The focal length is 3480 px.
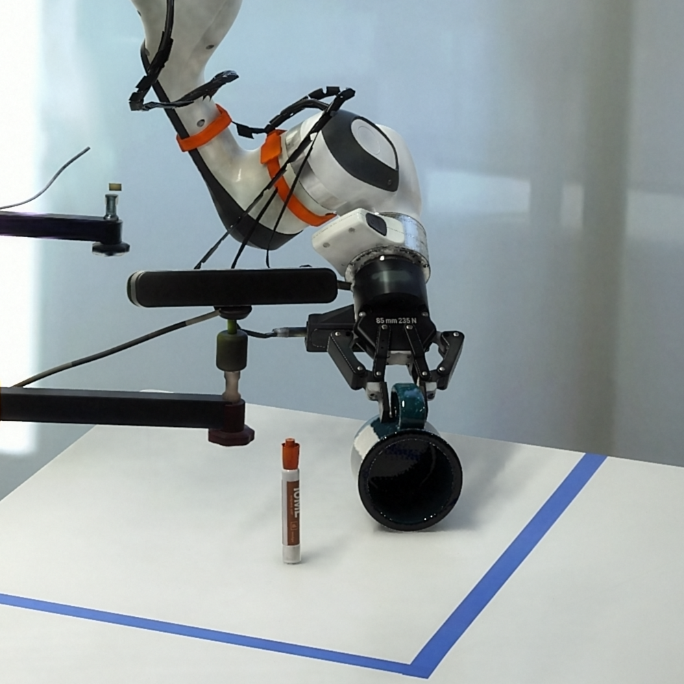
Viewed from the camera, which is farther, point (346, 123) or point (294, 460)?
point (346, 123)

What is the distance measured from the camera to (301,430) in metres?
3.682

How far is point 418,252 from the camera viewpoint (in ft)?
11.542

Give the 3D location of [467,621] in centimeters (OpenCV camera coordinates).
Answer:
(11.5, 25.7, 319.9)

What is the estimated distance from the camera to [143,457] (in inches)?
141.12

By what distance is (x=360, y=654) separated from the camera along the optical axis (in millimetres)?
3117

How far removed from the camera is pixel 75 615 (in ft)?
10.421

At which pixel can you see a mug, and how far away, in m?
[397, 462], 3.472 m

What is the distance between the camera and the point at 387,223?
3.512m

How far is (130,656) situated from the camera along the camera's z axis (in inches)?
121.74

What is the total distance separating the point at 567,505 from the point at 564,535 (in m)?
0.085

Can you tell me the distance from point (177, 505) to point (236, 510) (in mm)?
60

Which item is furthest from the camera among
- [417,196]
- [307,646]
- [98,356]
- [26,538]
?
[417,196]

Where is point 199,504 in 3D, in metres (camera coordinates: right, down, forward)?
(-0.141, 0.162, 3.460)

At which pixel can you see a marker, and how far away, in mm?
(290,532), 3309 mm

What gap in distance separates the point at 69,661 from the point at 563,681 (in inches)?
17.18

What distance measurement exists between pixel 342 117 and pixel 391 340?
0.234 metres

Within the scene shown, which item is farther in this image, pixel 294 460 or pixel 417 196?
pixel 417 196

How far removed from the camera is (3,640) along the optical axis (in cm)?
311.6
